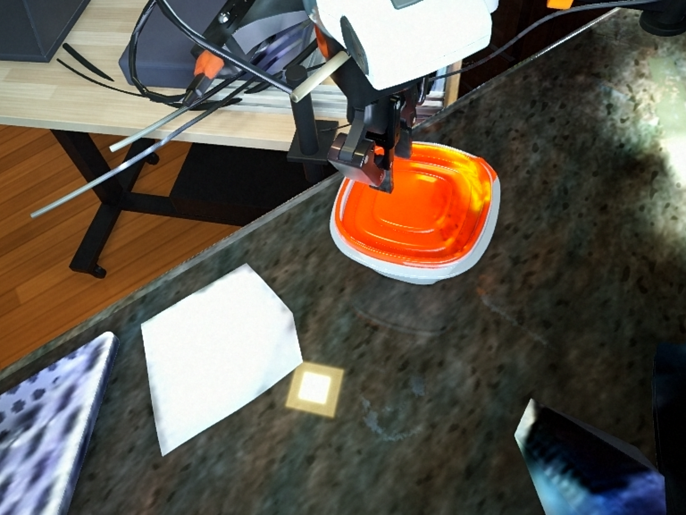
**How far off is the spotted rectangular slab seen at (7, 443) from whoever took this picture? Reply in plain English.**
I'd say 608 millimeters.

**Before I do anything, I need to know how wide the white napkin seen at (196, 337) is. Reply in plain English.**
I'd say 185 millimeters.

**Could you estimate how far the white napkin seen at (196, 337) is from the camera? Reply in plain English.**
Estimated at 656 millimeters.

